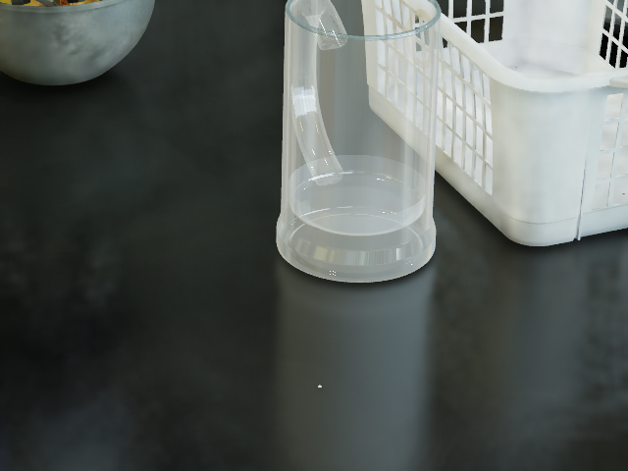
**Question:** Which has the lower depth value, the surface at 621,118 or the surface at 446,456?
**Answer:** the surface at 446,456

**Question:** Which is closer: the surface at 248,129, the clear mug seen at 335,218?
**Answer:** the clear mug seen at 335,218

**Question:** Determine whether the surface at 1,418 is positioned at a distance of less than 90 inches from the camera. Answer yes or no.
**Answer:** yes

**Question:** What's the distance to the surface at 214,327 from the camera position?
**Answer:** 47.3 inches

